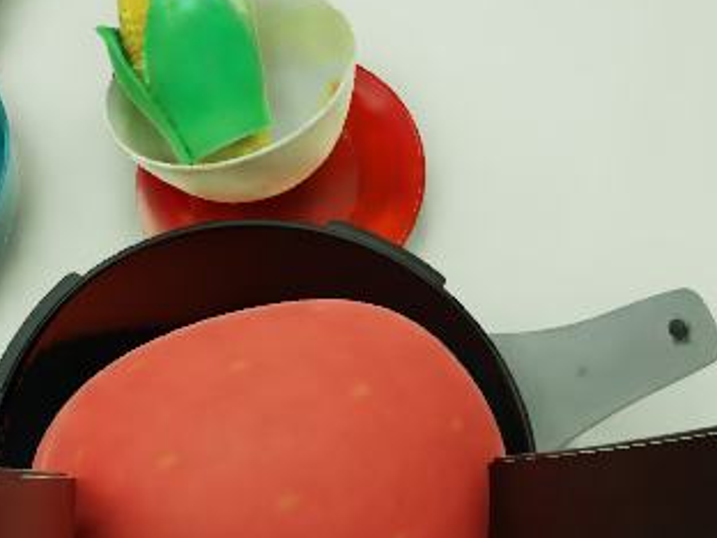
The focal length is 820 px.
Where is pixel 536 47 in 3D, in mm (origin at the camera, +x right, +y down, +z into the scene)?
(75, -87, 321)

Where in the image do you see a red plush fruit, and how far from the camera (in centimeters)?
[281, 511], 6.4 centimeters

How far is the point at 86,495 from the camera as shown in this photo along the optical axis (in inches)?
2.60

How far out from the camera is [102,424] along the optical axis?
6.9cm

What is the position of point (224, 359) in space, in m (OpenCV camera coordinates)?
(-0.012, 0.008, 0.073)

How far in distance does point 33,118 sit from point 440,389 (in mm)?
239

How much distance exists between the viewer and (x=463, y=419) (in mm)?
78

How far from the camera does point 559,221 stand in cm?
29.1

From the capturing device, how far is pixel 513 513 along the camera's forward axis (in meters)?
0.07

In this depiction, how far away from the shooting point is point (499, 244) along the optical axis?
0.28 m

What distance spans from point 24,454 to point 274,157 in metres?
0.10

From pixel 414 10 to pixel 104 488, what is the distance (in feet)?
0.93

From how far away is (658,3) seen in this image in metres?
0.34

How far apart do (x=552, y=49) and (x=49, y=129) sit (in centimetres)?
20.1

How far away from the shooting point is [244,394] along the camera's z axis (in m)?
0.07
